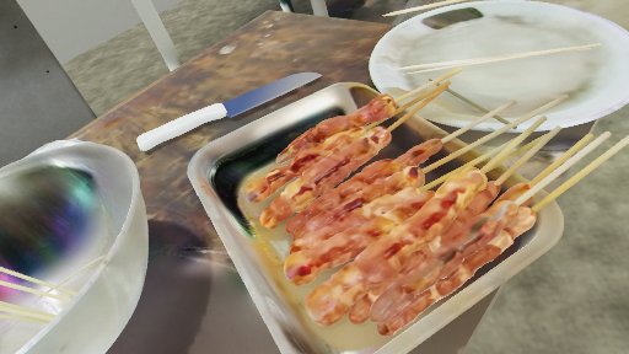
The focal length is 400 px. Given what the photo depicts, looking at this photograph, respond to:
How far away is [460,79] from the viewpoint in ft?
1.54

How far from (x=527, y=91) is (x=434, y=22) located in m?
0.21

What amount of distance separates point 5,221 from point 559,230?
469 millimetres

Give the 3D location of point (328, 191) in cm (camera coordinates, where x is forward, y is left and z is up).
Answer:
(36.1, -1.3, -1.3)

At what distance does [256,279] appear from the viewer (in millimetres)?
287

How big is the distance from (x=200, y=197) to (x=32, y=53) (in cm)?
48.8

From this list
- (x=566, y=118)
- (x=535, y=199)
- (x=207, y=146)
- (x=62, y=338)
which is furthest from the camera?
(x=207, y=146)

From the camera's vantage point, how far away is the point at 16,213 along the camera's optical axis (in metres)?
0.38

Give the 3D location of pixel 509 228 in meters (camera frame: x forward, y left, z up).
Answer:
(0.274, -0.134, -0.035)

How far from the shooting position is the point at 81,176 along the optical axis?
37.9cm

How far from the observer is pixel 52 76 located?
667 mm

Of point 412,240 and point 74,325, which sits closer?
point 74,325

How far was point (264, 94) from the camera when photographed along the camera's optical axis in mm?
550

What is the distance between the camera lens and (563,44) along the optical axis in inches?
18.76

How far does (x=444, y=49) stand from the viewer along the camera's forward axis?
20.78 inches

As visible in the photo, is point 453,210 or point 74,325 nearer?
point 74,325

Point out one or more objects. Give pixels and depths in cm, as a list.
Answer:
- meat skewer (300, 193): 36.7 cm

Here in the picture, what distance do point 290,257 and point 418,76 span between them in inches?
11.47
